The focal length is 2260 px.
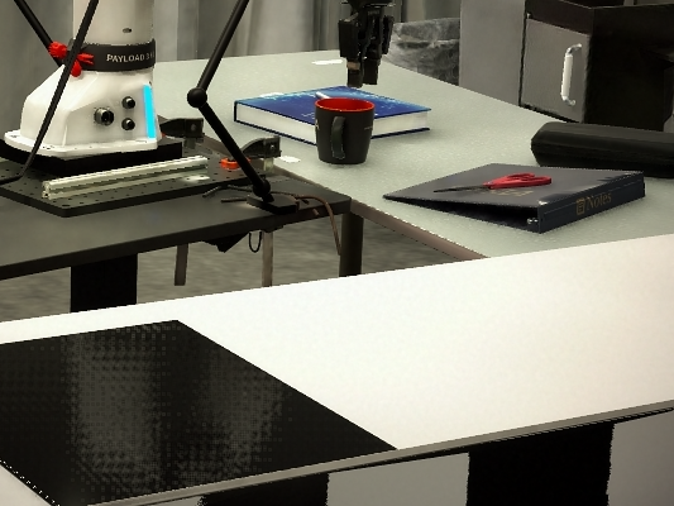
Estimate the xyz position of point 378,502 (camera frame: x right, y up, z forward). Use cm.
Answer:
(2.9, -17.3, 156.2)

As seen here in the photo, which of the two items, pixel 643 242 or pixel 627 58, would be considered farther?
pixel 627 58

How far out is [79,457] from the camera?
70.14 inches

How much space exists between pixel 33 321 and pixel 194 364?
198 millimetres

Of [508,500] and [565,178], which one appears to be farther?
[565,178]

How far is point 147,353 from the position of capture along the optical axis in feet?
6.687

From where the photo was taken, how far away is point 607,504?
1660mm

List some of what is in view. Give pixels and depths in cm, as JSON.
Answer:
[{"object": "dark blue binder", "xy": [587, 199], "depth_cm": 310.6}, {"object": "black mug", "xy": [344, 132], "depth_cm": 332.1}, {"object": "red handled scissors", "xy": [507, 181], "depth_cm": 316.1}]

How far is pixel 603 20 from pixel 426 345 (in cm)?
309.1

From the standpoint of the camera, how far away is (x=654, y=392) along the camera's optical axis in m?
2.012

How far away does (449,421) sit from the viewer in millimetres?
1914

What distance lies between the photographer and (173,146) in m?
3.148

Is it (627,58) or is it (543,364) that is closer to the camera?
(543,364)

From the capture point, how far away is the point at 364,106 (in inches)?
133.15

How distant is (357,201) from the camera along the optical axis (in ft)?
10.318

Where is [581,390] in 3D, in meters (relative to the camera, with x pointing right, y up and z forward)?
(0.217, -0.122, 2.010)

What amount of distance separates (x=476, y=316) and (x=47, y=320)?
41.7 centimetres

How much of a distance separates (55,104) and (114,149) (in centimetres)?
13.0
